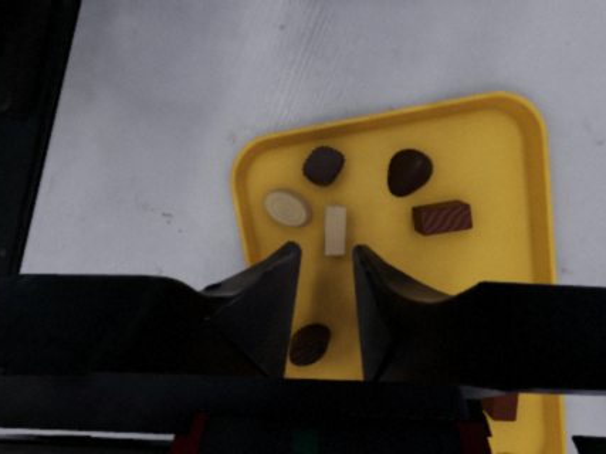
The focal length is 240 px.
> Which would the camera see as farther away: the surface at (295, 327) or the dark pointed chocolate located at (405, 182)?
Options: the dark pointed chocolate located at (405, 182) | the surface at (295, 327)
the surface at (295, 327)
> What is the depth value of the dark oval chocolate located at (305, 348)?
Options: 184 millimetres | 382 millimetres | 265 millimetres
184 millimetres
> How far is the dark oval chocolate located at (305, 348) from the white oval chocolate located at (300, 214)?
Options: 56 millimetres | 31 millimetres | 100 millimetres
100 millimetres
